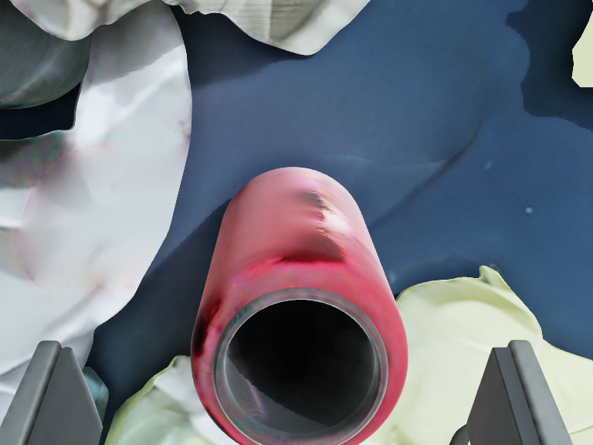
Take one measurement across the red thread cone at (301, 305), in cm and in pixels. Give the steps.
Physical span ≈ 4.0 cm
Edges: (199, 305), (397, 305)
Span in pixels = 397 − 199 = 198 px
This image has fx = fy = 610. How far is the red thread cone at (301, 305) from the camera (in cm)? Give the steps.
Distance = focal length × physical span / span in pixels = 610 × 4.0 / 198 = 12.3 cm
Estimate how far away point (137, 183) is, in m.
0.210
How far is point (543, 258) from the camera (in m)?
0.258
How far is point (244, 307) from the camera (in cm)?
11.7
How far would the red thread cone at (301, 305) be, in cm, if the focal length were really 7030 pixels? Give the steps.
Distance = focal length × physical span / span in pixels = 7030 × 4.0 / 198 = 142.0 cm
